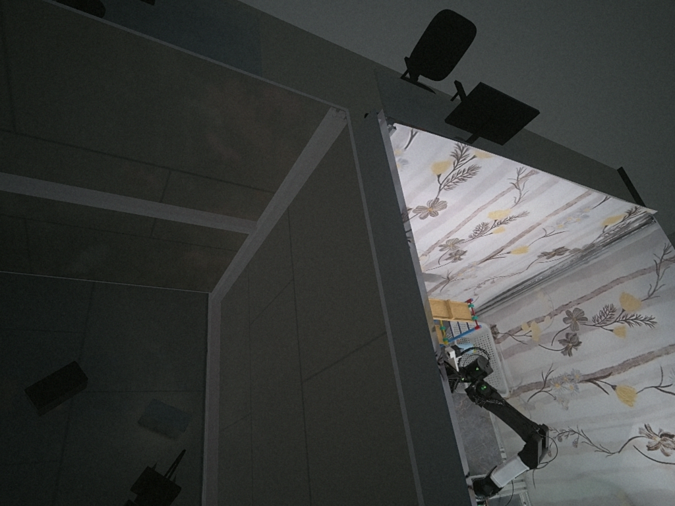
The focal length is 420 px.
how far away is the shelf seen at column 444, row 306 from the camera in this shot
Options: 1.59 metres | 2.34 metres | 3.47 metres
1.59 metres
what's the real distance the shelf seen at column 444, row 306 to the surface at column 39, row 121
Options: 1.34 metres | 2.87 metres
1.34 metres
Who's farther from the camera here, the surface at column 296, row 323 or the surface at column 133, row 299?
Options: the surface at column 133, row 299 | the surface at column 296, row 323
the surface at column 133, row 299
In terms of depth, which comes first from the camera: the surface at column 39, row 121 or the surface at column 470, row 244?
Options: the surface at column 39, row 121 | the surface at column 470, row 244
the surface at column 39, row 121
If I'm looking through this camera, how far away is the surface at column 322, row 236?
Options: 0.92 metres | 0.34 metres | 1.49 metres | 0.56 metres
0.92 metres
